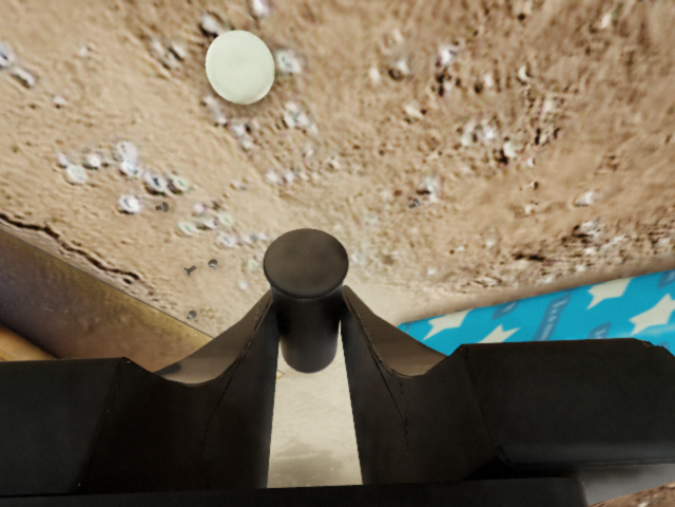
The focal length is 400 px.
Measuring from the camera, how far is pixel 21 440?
3.2cm

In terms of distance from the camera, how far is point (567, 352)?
0.121 ft

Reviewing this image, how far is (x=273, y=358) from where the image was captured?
131mm

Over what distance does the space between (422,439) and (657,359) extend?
0.089 feet

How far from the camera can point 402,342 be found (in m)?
0.09

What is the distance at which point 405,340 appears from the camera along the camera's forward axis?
92mm

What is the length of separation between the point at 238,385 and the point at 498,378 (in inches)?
2.39

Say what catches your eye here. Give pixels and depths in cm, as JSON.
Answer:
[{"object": "dark cylinder", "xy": [293, 264], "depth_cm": 11.6}, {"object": "round pale green disk", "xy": [247, 80], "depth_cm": 20.5}]

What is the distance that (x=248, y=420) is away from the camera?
9.1 centimetres

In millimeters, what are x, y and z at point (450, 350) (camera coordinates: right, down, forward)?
(82, 70, 294)

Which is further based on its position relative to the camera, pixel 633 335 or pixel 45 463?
pixel 633 335

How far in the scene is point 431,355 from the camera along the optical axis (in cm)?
8.1

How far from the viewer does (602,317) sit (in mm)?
296

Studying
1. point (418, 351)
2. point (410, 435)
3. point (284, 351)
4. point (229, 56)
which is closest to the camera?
point (410, 435)

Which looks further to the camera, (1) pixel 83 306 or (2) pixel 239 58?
(1) pixel 83 306

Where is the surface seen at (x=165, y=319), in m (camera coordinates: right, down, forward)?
(-0.128, 0.049, 0.288)

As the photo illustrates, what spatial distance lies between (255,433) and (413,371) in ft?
0.18

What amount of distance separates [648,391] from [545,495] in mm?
13
